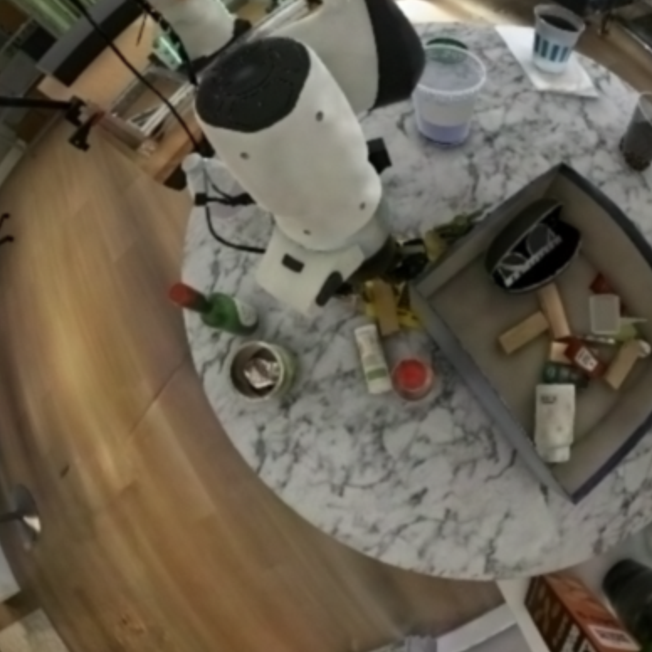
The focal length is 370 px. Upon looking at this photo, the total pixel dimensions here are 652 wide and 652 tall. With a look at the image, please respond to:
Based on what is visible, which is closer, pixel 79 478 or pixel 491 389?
pixel 491 389

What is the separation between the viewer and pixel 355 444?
1.574 ft

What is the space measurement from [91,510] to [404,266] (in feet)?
6.240

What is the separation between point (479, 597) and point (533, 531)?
3.078 feet

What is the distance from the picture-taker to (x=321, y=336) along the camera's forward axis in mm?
519

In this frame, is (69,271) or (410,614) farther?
(69,271)

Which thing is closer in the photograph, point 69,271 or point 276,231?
point 276,231

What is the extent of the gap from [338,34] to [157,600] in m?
1.999

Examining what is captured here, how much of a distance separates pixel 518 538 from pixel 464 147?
0.598m

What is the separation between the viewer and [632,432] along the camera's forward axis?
1.012 feet

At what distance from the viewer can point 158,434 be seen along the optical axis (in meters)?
1.391

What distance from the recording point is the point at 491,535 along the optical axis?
16.13 inches

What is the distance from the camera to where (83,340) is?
1.600 m

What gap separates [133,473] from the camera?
139.1 centimetres

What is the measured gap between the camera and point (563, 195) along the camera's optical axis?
40.9 cm

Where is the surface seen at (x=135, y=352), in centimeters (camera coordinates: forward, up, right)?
(149.3, -10.5, -85.9)

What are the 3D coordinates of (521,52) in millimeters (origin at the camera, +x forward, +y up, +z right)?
(528, 564, 396)
